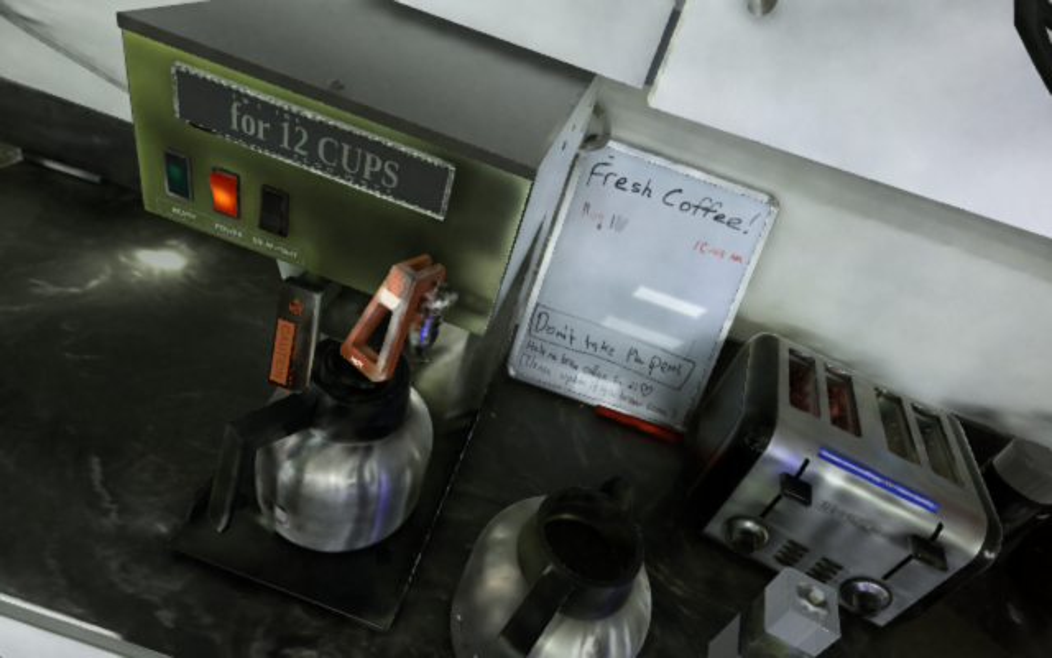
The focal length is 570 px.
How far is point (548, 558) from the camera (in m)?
0.434
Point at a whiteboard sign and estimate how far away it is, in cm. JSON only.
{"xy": [674, 285], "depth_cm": 79.6}
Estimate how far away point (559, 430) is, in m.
0.777
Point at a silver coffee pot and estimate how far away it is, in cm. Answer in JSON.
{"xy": [380, 464], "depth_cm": 50.4}
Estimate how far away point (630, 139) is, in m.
0.767
